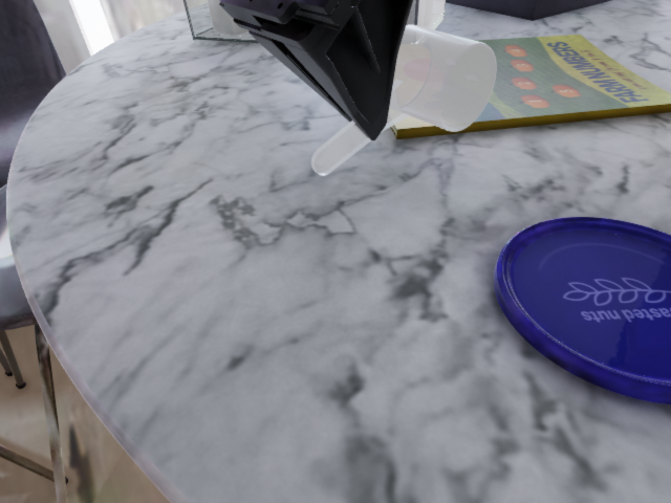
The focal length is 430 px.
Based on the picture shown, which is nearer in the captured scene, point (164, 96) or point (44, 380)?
point (164, 96)

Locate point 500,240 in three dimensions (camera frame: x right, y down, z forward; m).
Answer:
(0.073, -0.005, 0.189)

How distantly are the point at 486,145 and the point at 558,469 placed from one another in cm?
19.0

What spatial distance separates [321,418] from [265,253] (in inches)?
3.26

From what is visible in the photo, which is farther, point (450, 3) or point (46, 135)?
point (450, 3)

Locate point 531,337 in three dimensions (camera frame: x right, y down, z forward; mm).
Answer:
(66, 29, 144)

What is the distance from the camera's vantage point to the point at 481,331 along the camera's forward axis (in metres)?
0.15

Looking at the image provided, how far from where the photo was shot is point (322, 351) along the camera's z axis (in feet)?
0.49

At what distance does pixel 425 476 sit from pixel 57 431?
29.04 inches

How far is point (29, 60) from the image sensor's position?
1.12 meters

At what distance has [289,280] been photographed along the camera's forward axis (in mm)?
176

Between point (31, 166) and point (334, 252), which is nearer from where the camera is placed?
point (334, 252)

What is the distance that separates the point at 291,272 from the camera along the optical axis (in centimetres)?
18.0

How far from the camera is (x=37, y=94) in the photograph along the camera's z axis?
1.12 metres

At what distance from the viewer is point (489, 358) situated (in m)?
0.14

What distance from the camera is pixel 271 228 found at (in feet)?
0.67

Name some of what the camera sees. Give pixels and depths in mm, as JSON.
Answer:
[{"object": "chair", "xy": [31, 465], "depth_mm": 770}, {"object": "blue lid", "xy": [656, 320], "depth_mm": 147}]

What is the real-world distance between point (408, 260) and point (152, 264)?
0.11 meters
